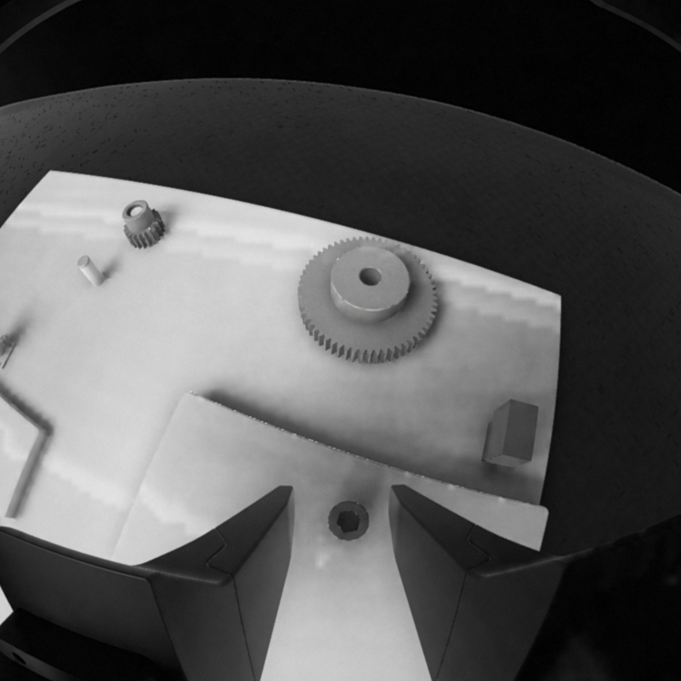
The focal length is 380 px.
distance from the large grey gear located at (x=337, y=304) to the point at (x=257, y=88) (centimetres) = 25
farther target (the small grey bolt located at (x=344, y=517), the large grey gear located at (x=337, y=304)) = large grey gear
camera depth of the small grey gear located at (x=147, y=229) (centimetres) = 18
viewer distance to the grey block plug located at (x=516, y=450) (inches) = 5
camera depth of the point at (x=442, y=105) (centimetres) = 27
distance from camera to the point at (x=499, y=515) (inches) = 5
